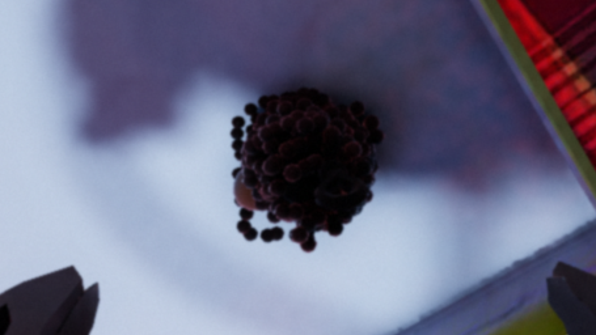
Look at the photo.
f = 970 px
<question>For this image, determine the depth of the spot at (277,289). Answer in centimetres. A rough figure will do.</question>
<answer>23cm</answer>
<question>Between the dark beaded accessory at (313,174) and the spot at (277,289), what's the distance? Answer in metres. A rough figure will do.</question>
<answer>0.04m</answer>
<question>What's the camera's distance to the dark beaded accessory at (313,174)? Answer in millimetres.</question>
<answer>202mm</answer>
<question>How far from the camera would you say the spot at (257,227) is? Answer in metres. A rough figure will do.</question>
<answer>0.23m</answer>
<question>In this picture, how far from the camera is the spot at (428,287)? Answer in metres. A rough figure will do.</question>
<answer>0.23m</answer>
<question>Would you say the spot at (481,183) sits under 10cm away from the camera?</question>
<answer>no</answer>
